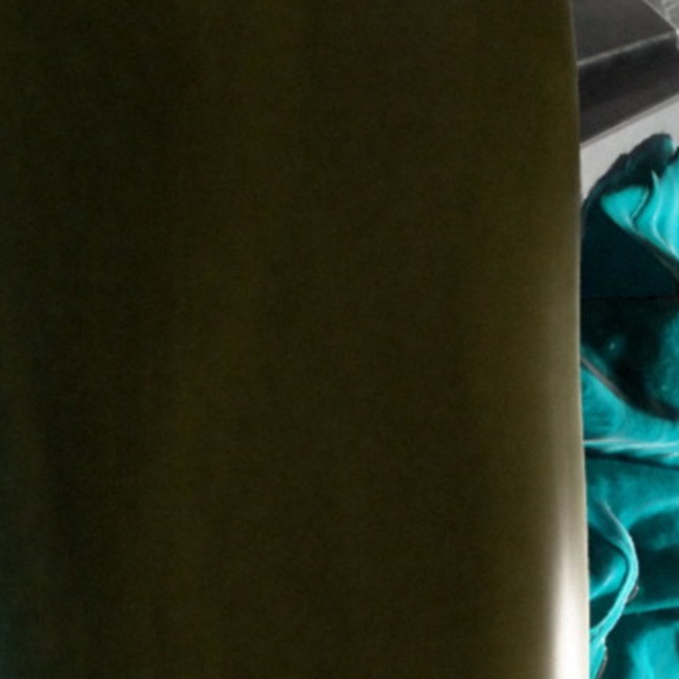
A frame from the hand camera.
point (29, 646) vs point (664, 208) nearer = point (29, 646)
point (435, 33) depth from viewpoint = 0.06 m
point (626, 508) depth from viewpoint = 0.25 m
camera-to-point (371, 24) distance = 0.06 m
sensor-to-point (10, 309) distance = 0.07 m
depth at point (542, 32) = 0.07 m
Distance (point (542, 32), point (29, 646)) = 0.05 m
